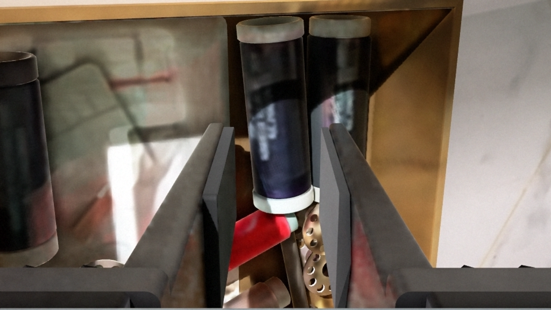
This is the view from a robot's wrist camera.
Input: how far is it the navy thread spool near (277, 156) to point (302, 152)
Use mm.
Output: 8 mm
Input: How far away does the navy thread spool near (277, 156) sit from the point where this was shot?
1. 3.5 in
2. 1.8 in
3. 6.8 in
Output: 3
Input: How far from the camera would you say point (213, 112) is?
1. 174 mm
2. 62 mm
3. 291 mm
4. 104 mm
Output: 1
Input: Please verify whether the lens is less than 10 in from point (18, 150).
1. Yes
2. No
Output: 1
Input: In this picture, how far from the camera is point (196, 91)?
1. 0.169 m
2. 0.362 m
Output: 1
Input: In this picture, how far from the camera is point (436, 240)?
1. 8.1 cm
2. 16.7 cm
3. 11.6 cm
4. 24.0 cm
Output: 2
